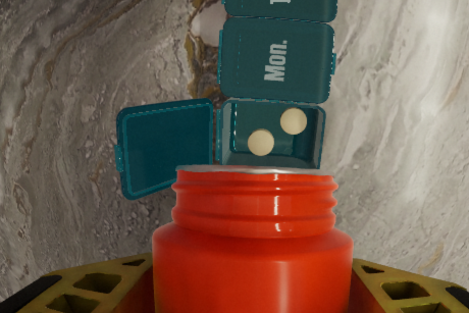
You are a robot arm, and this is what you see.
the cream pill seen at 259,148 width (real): 11 millimetres
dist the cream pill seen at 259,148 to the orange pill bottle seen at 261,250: 75 millimetres
